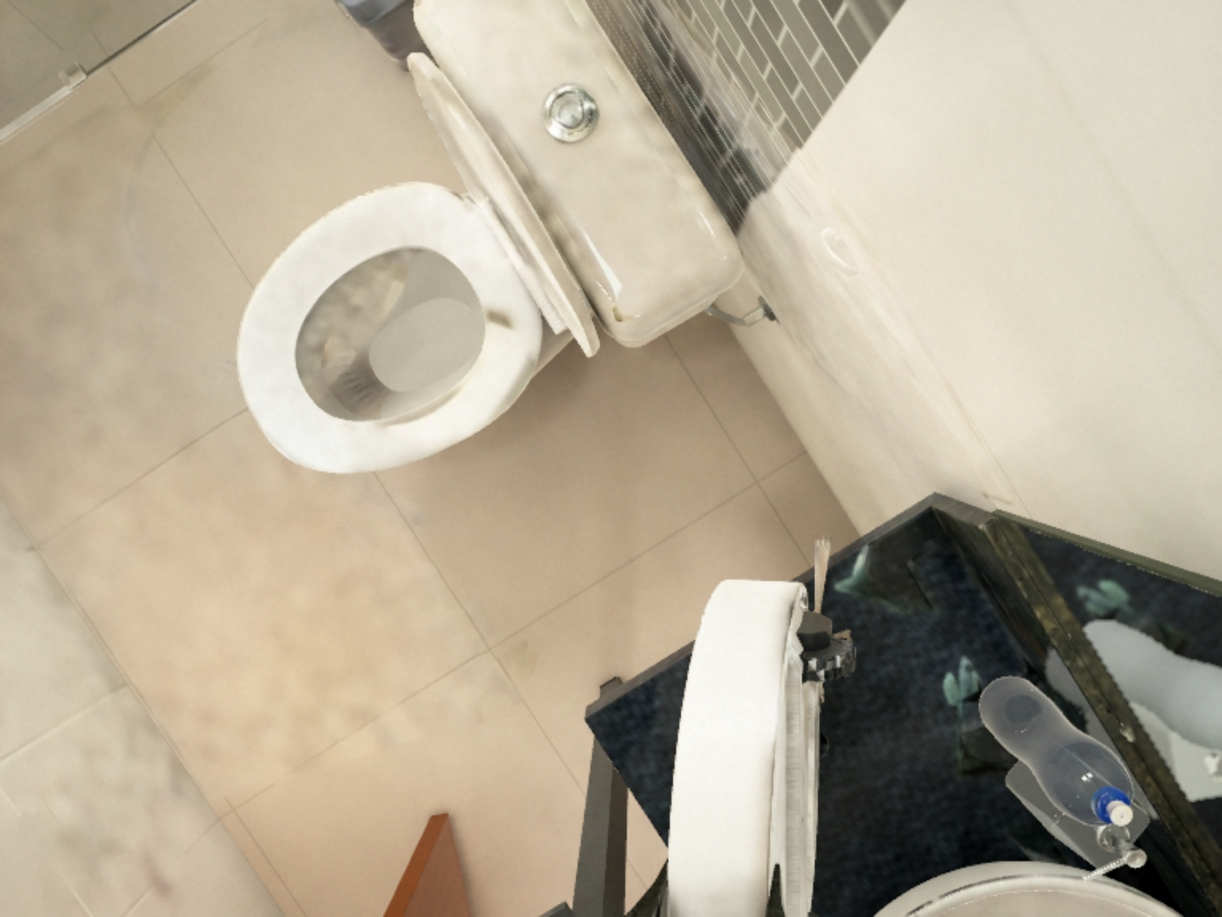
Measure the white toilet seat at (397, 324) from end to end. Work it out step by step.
Real size ≈ 42.9 cm
Edge pixels: (251, 413), (509, 258)
Apparent size = √((509 − 251)² + (413 − 258)²) = 301 px
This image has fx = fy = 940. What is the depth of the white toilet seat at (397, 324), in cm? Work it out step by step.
Distance from the camera = focal length × real size / apparent size = 940 × 42.9 / 301 = 134.0 cm
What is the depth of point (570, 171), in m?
0.954
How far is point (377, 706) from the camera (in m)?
1.815
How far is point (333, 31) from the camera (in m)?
1.718
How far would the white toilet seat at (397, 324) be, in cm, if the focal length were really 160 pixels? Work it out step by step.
Distance from the camera = focal length × real size / apparent size = 160 × 42.9 / 301 = 22.8 cm
